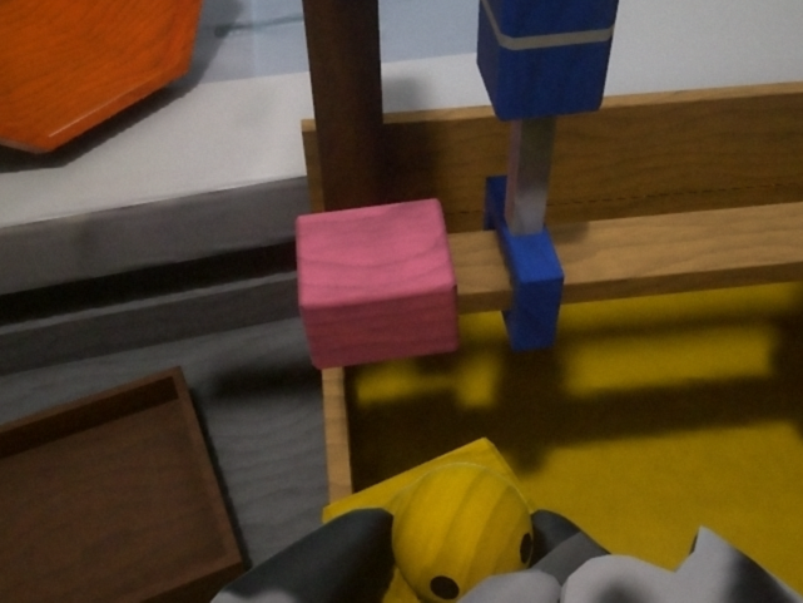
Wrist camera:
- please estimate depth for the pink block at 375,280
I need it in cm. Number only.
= 16.2
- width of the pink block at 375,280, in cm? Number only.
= 2.8
